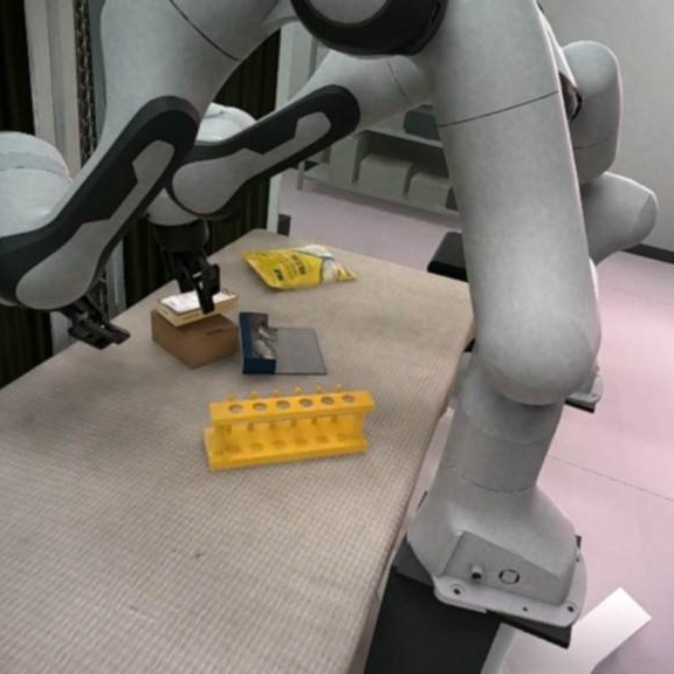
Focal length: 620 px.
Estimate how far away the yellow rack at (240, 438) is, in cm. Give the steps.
Actual span ≈ 22.1 cm
Edge pixels: (203, 434), (365, 413)
Apparent span = √((365 - 203)² + (434 - 413)²) = 163 px
Depth = focal length · actual span / apparent span = 620 · 22.1 / 163 = 84.1 cm
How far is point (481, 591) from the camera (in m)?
0.699
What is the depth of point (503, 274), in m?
0.522
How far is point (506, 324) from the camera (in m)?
0.504
